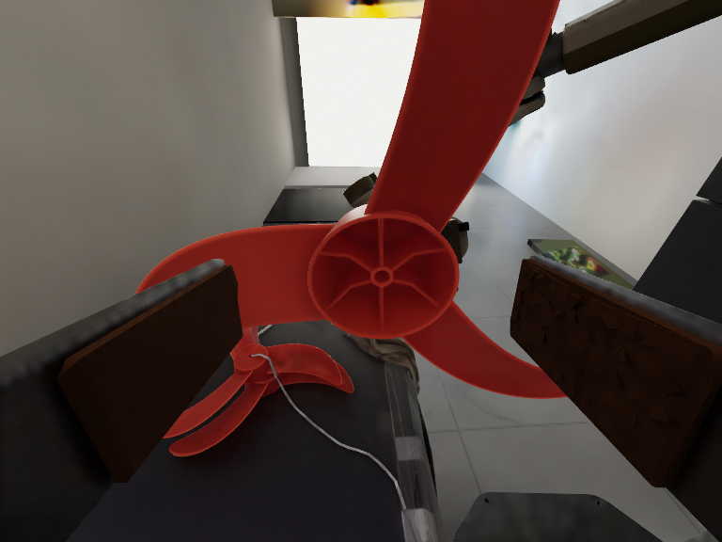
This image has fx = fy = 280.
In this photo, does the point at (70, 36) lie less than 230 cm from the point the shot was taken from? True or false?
true

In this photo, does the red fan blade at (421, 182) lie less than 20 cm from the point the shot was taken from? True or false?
true

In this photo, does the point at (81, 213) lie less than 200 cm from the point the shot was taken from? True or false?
true

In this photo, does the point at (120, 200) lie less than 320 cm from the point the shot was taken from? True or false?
true

